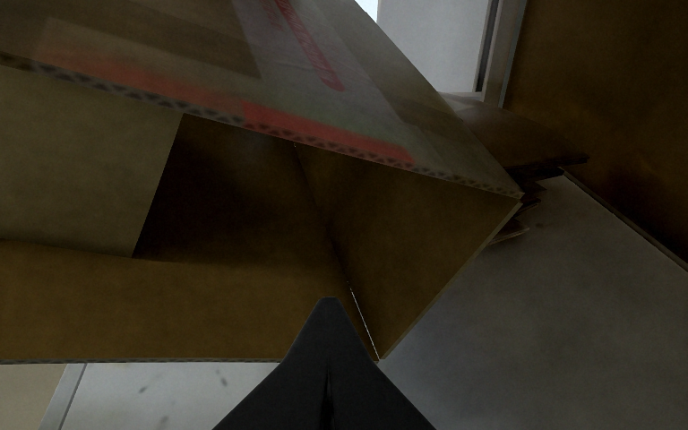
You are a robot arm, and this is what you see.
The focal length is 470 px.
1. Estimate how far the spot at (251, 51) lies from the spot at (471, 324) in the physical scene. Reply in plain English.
The distance separating the spot at (471, 324) and the spot at (251, 51) is roughly 283 millimeters.
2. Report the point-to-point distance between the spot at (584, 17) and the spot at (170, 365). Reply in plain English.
The estimated distance from the spot at (170, 365) to the spot at (584, 17) is 595 millimeters.
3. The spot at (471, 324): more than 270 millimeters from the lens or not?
yep
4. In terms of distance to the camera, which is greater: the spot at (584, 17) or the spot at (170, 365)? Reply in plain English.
From the camera's viewpoint, the farther of the spot at (584, 17) and the spot at (170, 365) is the spot at (584, 17).
